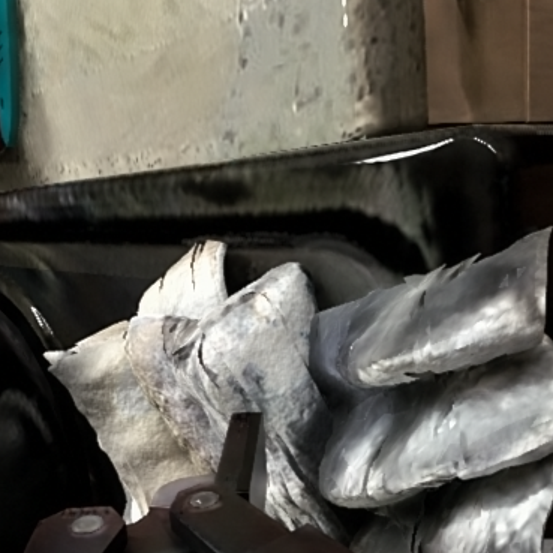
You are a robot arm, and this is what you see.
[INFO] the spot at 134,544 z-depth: 10.8 centimeters
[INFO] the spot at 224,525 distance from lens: 10.3 centimeters
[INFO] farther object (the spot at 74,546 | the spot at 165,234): The spot at 165,234
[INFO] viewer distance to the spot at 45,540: 10.1 centimeters
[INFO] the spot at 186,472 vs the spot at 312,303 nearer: The spot at 312,303
